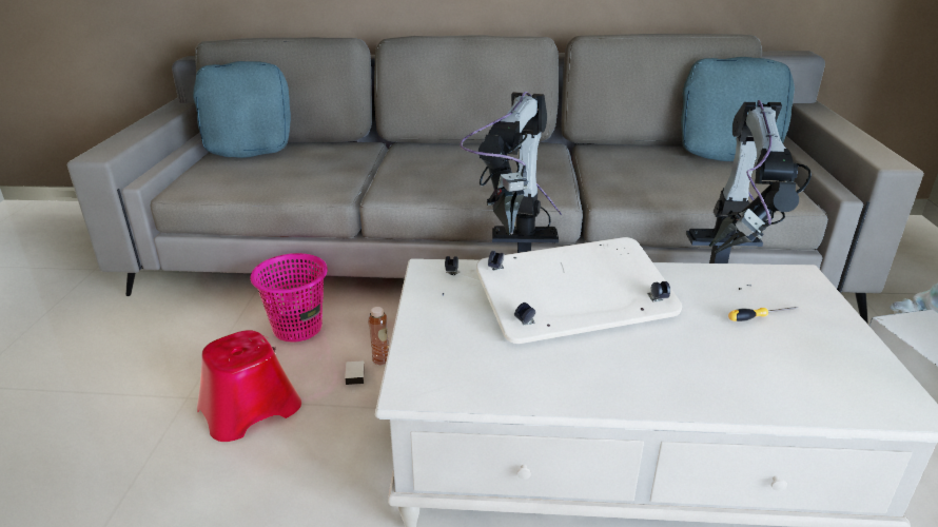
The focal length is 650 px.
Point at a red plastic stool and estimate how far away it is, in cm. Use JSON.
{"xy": [249, 363], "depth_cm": 192.5}
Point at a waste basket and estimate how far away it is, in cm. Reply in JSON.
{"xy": [308, 321], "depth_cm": 240.9}
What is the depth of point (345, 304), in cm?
259.9
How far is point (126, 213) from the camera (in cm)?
251.0
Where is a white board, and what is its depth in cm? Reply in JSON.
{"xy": [571, 272], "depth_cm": 176.6}
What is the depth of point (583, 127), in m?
2.751
